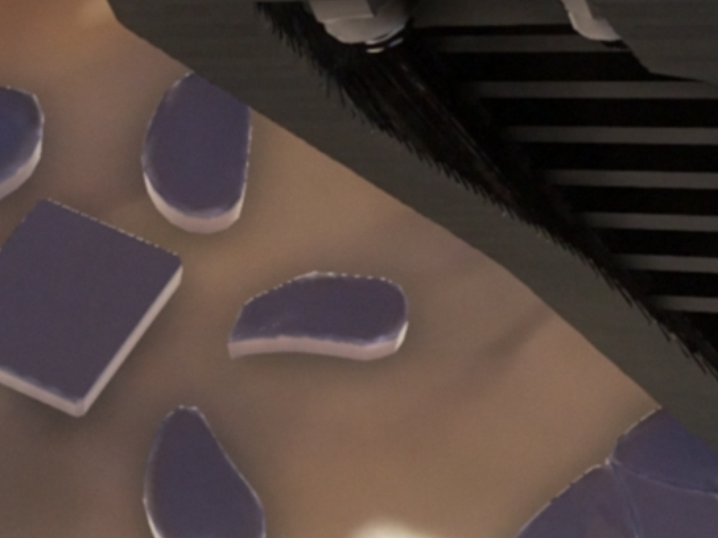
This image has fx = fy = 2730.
Input: depth from camera for pixel (x=663, y=389)
A) 2.322m
B) 0.507m
C) 0.237m
D) 1.085m
Output: C
Input: From the camera, how far is pixel (x=264, y=38)?
A) 0.439m
B) 0.207m
Output: B
Input: Distance of pixel (x=380, y=52) relative to pixel (x=264, y=38), in metres?
Output: 0.013m
Input: Okay, pixel (x=573, y=112) versus pixel (x=219, y=115): which one's closer to the camera?
A) pixel (x=573, y=112)
B) pixel (x=219, y=115)
Output: A
Input: does pixel (x=686, y=5) sit further than 0.32m away from the lens
A) No
B) Yes
Output: A
Input: Along the viewing direction, how far away is pixel (x=380, y=52)?
A) 0.217m
B) 0.134m
Output: A
